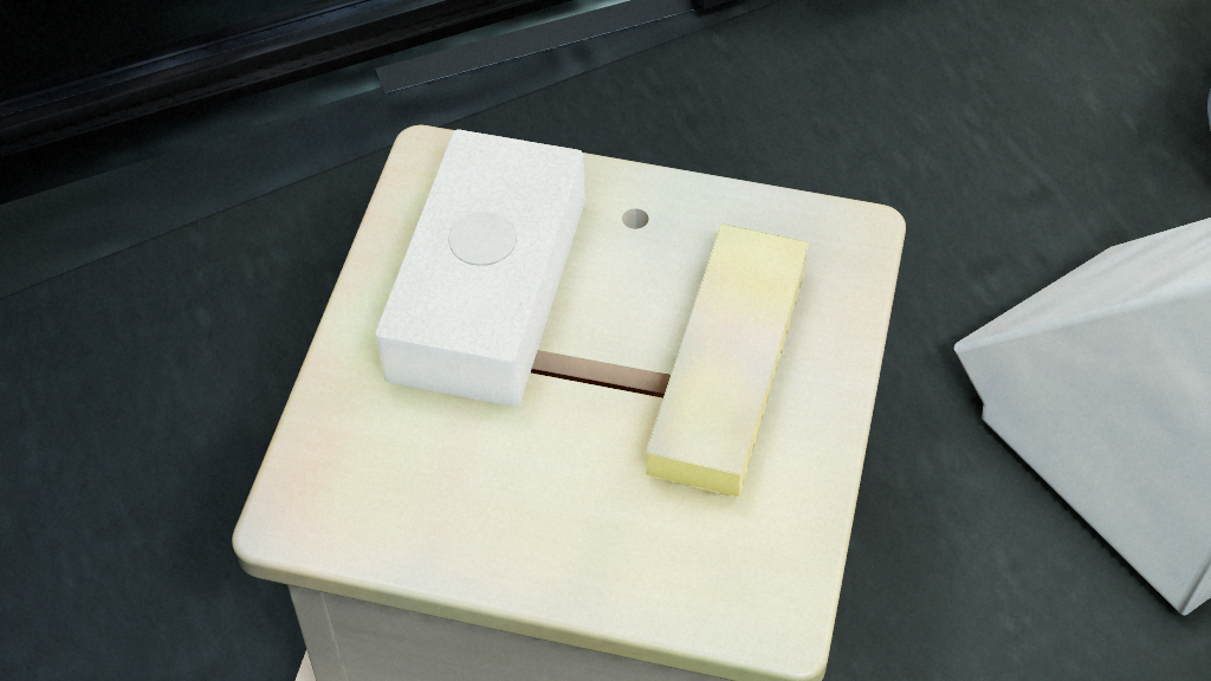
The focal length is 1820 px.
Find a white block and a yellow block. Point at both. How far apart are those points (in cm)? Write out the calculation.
White block: pixel (478, 247), depth ≈ 47.7 cm
Yellow block: pixel (718, 368), depth ≈ 46.5 cm
Difference across the image ≈ 7.0 cm
Depth difference = 47.7 - 46.5 = 1.2 cm
Straight-line distance = sqrt(difference across the image^2 + depth difference^2) = sqrt(7.0^2 + 1.2^2) = 7.1 cm
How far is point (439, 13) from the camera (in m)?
0.699
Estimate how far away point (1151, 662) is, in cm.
54.9
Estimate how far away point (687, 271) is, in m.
0.500
